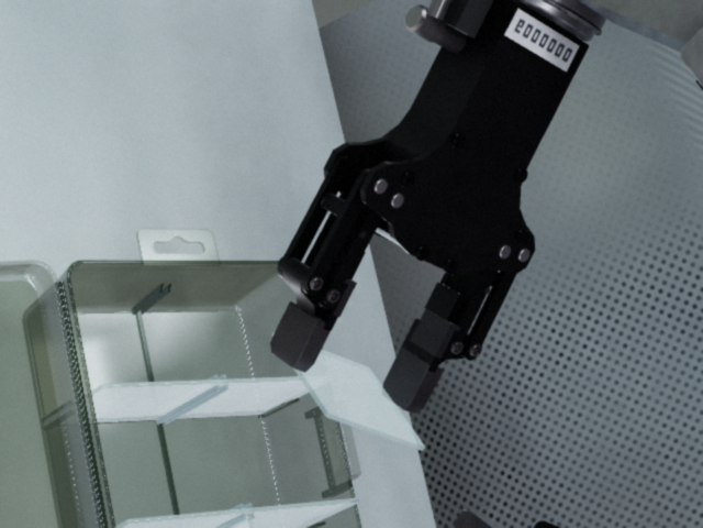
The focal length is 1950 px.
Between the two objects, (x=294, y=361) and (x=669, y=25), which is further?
(x=294, y=361)

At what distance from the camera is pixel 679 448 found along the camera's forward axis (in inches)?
34.80

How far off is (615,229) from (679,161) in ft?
0.147

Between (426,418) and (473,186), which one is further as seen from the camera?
(426,418)

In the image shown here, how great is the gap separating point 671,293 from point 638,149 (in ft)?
0.224

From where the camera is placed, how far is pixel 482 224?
2.322 feet

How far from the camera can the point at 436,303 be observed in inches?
28.64

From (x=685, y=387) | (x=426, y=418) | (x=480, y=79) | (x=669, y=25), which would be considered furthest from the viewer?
(x=426, y=418)

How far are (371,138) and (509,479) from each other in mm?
184

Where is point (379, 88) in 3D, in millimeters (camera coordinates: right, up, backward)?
(14, 87, -967)

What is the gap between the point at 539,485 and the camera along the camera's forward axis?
915 mm

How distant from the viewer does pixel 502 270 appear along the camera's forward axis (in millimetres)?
722

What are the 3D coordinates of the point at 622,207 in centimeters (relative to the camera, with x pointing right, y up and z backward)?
(12.6, 2.6, -90.9)

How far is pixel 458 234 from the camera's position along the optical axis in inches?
27.65

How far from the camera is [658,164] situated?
89.8 cm

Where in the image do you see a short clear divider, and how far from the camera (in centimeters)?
(354, 395), 70.7 centimeters

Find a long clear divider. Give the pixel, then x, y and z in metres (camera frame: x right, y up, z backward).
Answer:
[148, 396], at (-0.080, -0.052, -0.771)

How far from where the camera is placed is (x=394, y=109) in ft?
3.160

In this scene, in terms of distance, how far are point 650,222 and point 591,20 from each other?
0.230 metres
